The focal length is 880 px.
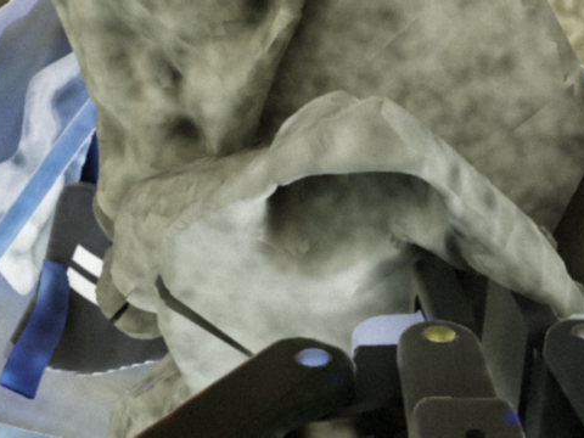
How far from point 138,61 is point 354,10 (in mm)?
60

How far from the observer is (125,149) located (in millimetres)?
253

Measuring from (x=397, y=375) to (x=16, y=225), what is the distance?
0.365 meters

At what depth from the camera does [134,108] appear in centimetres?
24.4

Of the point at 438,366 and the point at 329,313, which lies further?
the point at 329,313

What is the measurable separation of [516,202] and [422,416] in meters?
0.152

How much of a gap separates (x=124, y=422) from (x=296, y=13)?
0.230m

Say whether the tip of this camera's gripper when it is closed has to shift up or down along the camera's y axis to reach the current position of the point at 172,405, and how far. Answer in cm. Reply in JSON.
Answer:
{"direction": "down", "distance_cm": 4.3}

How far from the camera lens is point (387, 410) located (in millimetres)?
121

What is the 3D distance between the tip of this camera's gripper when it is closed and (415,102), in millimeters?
81

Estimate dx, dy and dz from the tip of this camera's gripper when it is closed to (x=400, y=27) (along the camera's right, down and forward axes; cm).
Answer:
(-0.3, -6.4, 6.0)

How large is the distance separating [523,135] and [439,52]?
32 mm

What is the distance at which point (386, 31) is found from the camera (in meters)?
0.234

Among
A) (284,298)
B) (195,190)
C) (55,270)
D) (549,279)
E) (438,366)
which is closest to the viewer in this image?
(438,366)

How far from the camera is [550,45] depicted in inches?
8.72

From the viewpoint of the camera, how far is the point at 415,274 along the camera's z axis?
6.13 inches

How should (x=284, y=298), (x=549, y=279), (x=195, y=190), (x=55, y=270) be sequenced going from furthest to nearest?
(x=55, y=270) > (x=195, y=190) > (x=284, y=298) > (x=549, y=279)

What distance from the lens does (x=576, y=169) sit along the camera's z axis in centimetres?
23.5

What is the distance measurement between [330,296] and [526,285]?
3.7 cm

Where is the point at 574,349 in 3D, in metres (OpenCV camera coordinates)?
(0.039, 0.018, 0.122)

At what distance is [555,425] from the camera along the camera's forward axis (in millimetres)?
128

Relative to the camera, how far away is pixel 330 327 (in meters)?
0.165

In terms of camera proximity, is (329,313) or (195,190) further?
(195,190)

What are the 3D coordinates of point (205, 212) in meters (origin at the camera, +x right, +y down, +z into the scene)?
(-0.015, -0.001, 0.152)

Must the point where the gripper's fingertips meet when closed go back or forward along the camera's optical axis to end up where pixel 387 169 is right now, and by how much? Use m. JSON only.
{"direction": "back", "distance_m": 0.045}

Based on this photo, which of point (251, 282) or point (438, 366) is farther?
point (251, 282)

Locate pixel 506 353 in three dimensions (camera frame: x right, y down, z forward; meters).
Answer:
(0.036, 0.022, 0.146)
